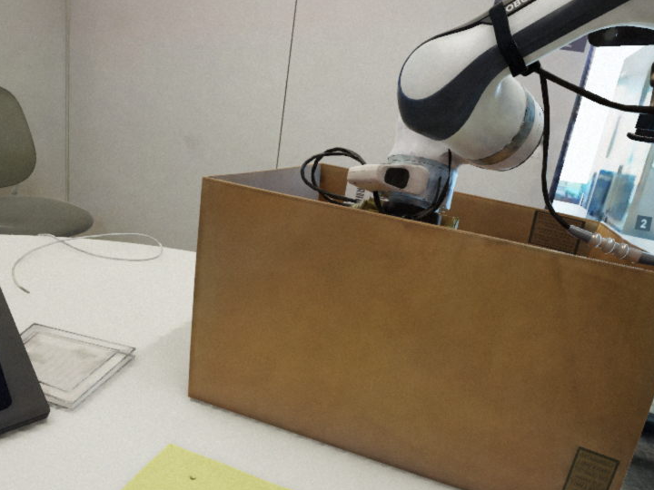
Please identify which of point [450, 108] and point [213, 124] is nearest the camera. Point [450, 108] is closer.
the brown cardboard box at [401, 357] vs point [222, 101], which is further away point [222, 101]
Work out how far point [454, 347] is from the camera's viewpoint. 0.43 m from the camera.
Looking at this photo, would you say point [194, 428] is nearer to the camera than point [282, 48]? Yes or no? Yes
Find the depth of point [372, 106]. Its depth is about 1.97 m.
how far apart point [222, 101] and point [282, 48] That's roughly 0.39 m.
